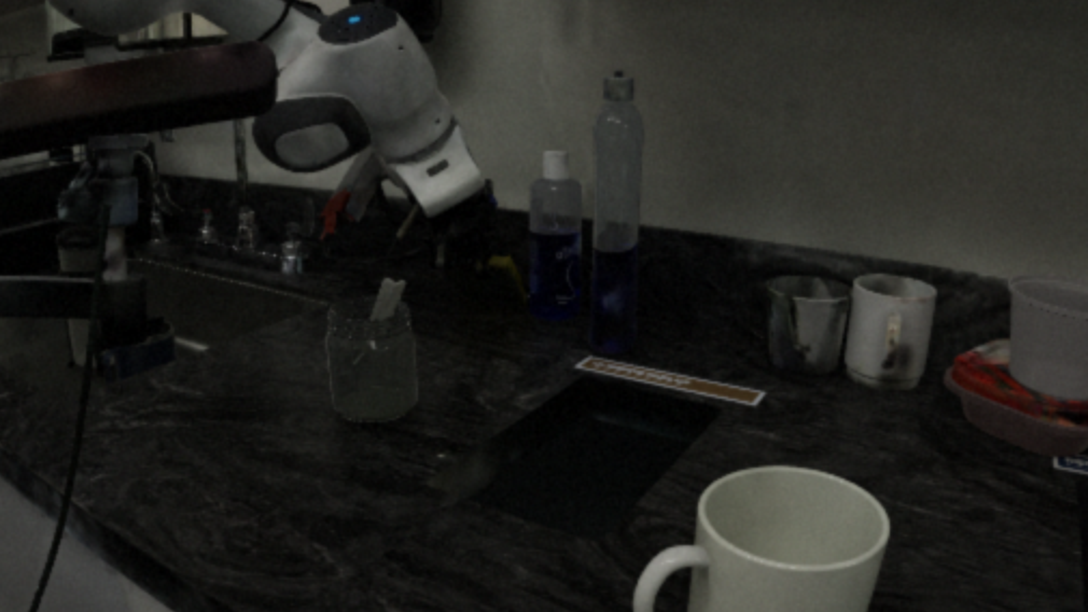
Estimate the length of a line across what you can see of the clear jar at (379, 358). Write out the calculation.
Physical span ≈ 7.1 cm
Edges: (327, 362), (415, 357)
Apparent span = √((415 - 327)² + (362 - 357)²) = 88 px
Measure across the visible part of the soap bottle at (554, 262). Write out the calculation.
Physical span ≈ 15.5 cm
Edges: (554, 320), (556, 179)
Apparent span = √((556 - 554)² + (320 - 179)²) = 141 px
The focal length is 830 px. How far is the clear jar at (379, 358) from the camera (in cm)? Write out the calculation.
Depth = focal length × physical span / apparent span = 830 × 7.1 / 88 = 67.0 cm
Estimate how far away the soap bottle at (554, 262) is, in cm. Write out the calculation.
Depth = focal length × physical span / apparent span = 830 × 15.5 / 141 = 91.2 cm
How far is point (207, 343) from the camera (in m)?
1.209
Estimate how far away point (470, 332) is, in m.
0.877
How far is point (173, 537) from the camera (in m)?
0.496
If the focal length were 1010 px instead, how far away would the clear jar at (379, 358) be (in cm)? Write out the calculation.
Depth = focal length × physical span / apparent span = 1010 × 7.1 / 88 = 81.5 cm
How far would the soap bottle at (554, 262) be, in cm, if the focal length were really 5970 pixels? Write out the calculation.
Depth = focal length × physical span / apparent span = 5970 × 15.5 / 141 = 656.3 cm
